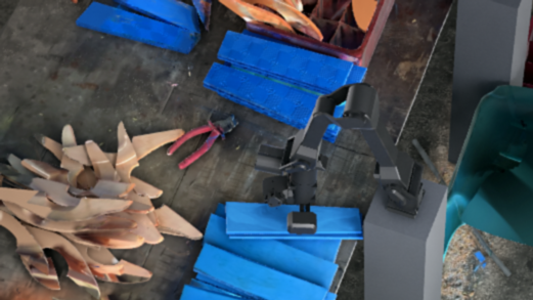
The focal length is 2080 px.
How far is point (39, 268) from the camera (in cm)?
449.0
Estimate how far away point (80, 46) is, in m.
4.782
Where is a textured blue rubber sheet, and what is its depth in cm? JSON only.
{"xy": [247, 88], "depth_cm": 461.0}
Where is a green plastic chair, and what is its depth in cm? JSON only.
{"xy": [517, 141], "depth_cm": 481.7}
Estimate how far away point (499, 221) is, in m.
4.727
